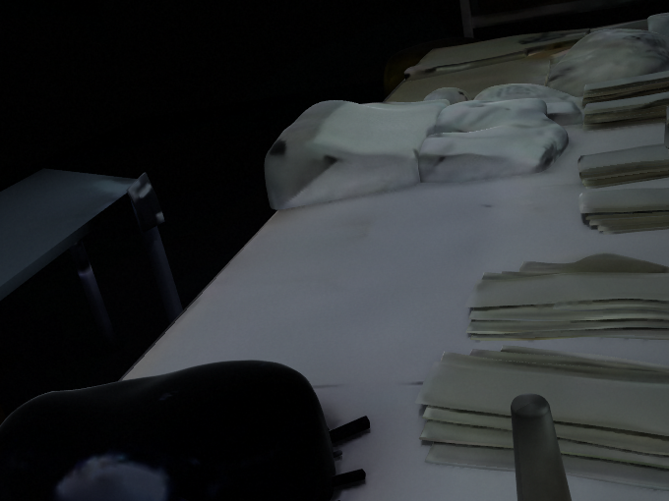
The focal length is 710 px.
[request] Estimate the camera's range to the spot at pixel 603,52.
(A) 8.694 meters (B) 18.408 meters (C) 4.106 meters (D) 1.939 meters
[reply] D
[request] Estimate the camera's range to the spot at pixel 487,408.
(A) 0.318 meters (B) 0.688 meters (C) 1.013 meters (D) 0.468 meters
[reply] B
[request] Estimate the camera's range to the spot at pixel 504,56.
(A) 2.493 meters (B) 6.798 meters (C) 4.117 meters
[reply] A
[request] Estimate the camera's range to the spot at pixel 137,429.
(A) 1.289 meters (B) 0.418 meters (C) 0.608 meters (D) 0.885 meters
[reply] C
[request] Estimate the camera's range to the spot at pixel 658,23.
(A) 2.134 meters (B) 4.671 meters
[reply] A
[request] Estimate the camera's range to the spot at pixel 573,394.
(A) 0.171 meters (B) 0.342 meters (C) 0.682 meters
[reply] C
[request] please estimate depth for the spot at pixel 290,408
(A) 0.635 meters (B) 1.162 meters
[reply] A
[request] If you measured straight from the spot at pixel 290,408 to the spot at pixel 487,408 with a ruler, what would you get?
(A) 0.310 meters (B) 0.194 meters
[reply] B
